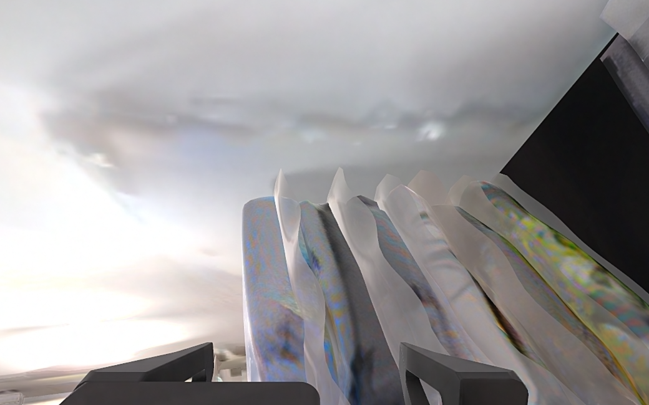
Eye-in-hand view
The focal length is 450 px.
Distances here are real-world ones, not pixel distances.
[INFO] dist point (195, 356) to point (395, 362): 0.101m
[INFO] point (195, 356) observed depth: 0.177m
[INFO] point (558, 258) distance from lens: 0.289m
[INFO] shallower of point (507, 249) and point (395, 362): Point (395, 362)
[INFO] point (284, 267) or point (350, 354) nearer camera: Point (350, 354)
